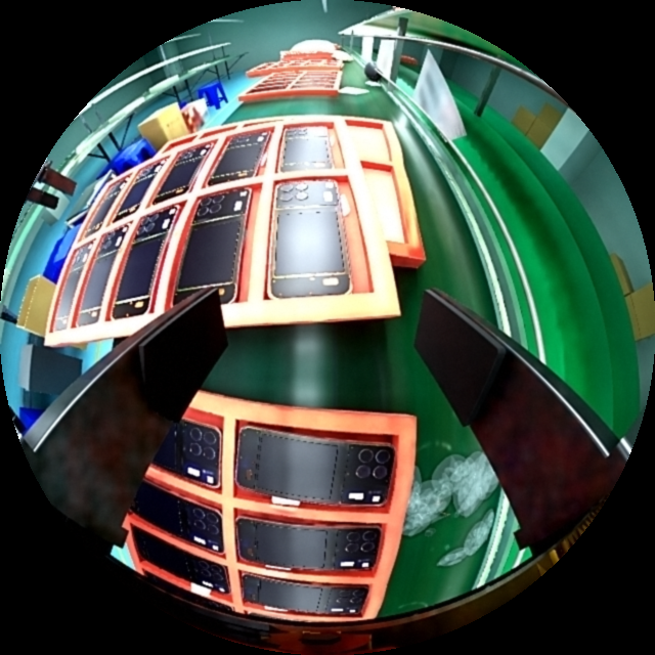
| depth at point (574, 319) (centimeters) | 25 |
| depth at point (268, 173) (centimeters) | 24 |
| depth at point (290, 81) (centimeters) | 56 |
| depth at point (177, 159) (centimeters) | 27 |
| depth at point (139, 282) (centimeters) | 20 |
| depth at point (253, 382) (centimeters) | 24 |
